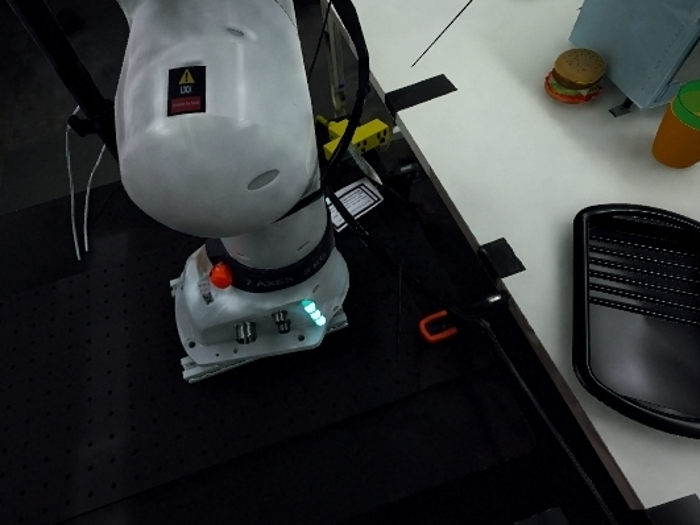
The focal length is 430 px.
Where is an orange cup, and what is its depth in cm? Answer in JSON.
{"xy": [669, 152], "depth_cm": 55.9}
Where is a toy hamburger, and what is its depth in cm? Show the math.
Pixel: (567, 79)
Endpoints: (570, 103), (580, 48)
Apparent size = sqrt((580 - 570)**2 + (103 - 48)**2) = 56 px
Physical size ~ 8.1 cm
Distance from the camera = focal length * physical size / apparent size = 430 * 8.1 / 56 = 62.2 cm
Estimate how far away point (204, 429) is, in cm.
50.6
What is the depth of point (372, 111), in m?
1.809
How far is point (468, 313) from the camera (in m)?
0.505
